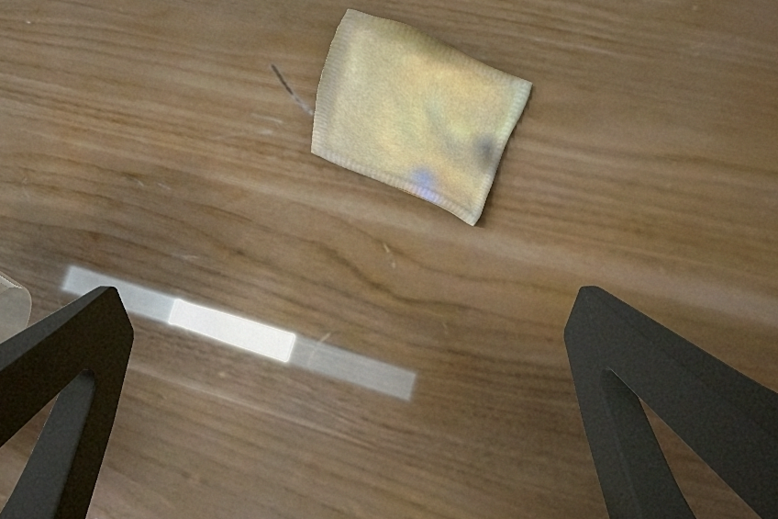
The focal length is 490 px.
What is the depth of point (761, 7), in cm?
25.2
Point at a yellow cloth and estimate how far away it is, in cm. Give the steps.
Pixel: (443, 154)
Edges: (322, 71), (502, 153)
Size in the image = √((502 - 322)² + (153 - 71)²) = 198 px
True size ≈ 9.9 cm
Depth = focal length × true size / size in the image = 490 × 9.9 / 198 = 24.5 cm
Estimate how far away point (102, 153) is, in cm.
27.6
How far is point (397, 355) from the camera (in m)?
0.242
